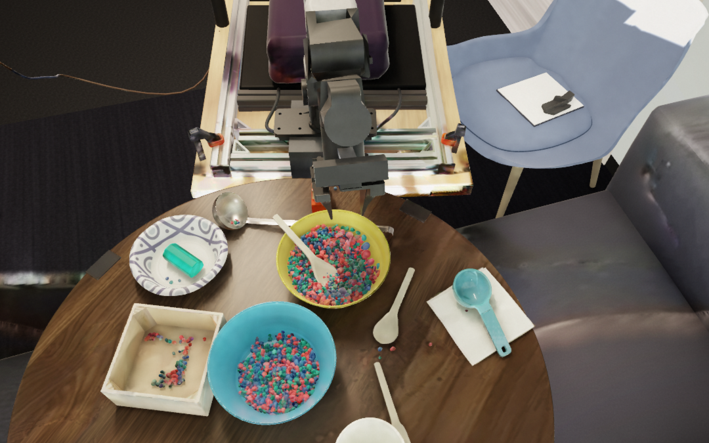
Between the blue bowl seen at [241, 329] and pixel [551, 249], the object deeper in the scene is pixel [551, 249].
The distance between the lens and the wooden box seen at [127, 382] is 82 centimetres.
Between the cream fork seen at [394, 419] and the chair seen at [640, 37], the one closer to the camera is the cream fork.
